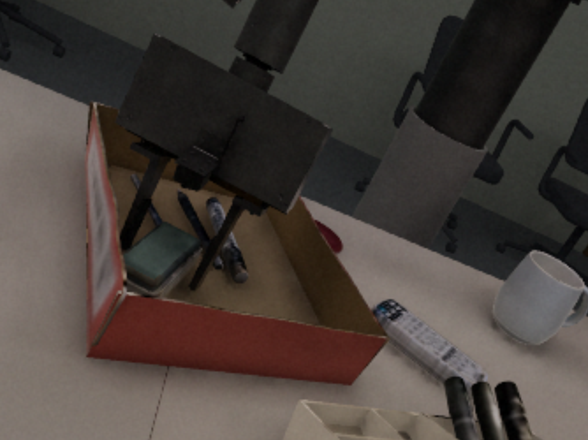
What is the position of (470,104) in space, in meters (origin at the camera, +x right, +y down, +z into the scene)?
(0.294, -0.190, 1.113)

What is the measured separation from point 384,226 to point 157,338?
75.0 centimetres

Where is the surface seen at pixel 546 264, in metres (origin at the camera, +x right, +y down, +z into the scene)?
(0.342, 0.061, 0.884)

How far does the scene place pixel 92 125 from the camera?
2.384ft

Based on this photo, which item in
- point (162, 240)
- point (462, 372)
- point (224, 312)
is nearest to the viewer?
point (224, 312)

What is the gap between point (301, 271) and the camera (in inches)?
28.80

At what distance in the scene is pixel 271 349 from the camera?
0.547 m

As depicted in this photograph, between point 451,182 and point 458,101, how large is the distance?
0.139 metres

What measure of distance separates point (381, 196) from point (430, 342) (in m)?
0.540

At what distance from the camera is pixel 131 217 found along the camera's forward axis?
611mm

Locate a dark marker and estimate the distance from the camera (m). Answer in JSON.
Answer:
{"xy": [462, 409], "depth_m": 0.512}

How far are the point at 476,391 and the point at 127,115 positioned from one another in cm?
37.4

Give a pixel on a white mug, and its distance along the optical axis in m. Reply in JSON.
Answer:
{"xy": [539, 310], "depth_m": 0.816}

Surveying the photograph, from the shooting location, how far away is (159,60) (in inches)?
23.05

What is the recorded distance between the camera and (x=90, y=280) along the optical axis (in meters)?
0.573

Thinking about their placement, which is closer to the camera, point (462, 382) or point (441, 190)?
point (462, 382)

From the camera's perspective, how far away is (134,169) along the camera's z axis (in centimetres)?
79.7

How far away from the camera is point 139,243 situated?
60.1 centimetres

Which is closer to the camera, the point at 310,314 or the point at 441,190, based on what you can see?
the point at 310,314
